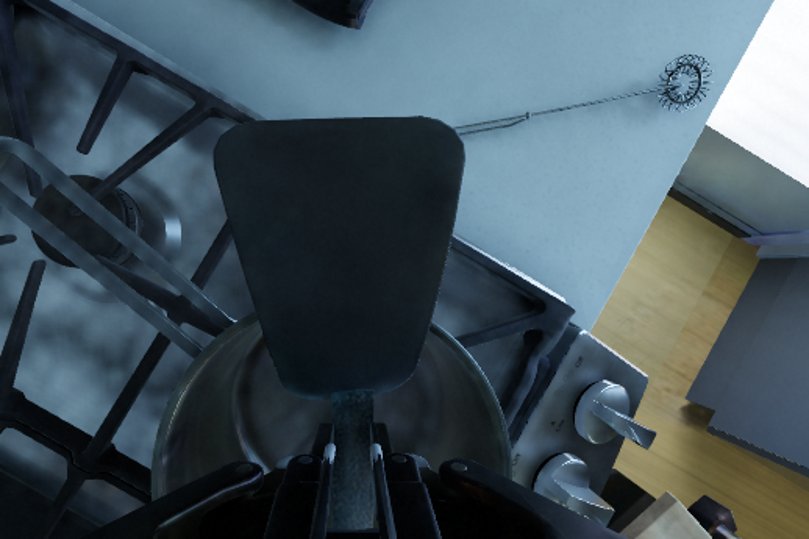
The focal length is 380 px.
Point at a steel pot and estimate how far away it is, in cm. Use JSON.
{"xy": [200, 430], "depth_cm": 21.4}
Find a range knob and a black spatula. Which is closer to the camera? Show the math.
Range knob: at (598, 410), depth ≈ 28.6 cm
Black spatula: at (363, 308), depth ≈ 14.8 cm
Comparison: 14.8 < 28.6
Answer: black spatula
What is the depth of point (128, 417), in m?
0.348
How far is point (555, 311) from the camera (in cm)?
28.4
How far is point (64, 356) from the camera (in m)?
0.347
